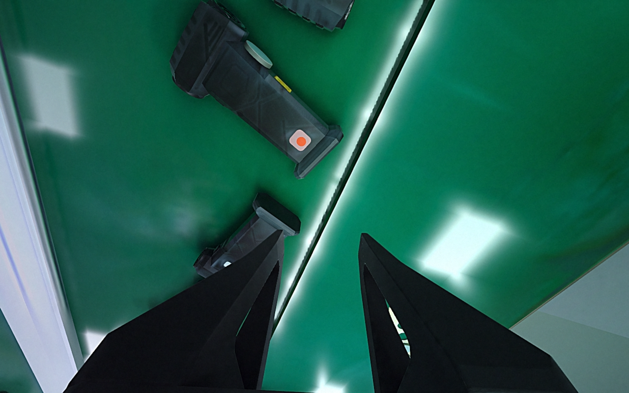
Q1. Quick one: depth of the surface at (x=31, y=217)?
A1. About 0.312m.

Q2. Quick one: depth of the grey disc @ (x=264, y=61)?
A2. About 0.200m.

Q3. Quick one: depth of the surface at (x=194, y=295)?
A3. About 0.057m.

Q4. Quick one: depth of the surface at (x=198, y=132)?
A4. About 0.263m.

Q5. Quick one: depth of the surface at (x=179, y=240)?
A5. About 0.344m.

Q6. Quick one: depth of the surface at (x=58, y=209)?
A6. About 0.324m.

